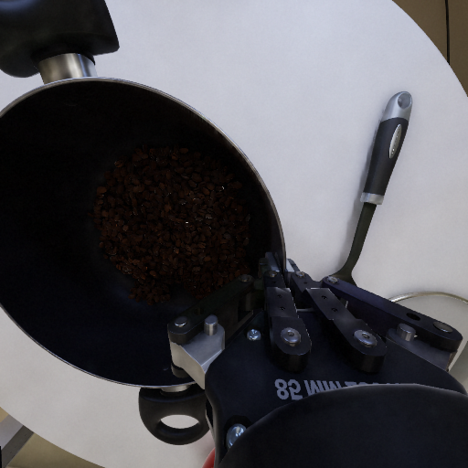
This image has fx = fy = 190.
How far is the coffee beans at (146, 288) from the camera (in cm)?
25.8
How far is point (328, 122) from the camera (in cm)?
24.0
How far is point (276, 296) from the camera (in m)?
0.094
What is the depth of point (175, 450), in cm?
39.7
